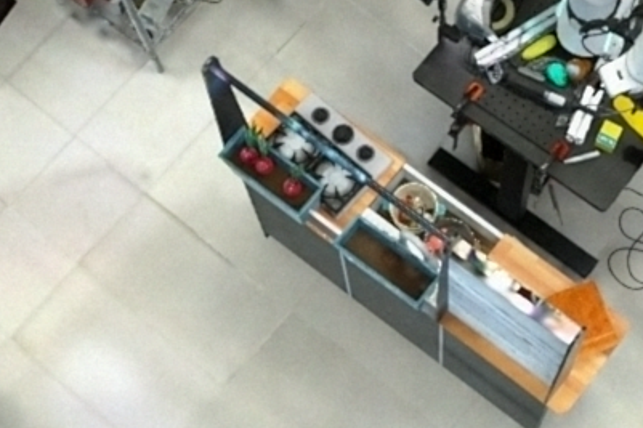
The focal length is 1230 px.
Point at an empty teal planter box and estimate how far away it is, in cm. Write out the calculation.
Position in the image: (366, 250)
Edges: (344, 229), (432, 294)
Apparent span = sqrt((432 - 344)^2 + (294 - 229)^2) = 109 px
Real span: about 26.6 cm
Distance = focal length * real span / apparent span = 1230 * 26.6 / 109 = 300.2 cm
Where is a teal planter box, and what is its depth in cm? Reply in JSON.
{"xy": [289, 204], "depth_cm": 302.9}
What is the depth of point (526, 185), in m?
3.465
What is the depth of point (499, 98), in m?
3.066
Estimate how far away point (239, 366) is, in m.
3.667
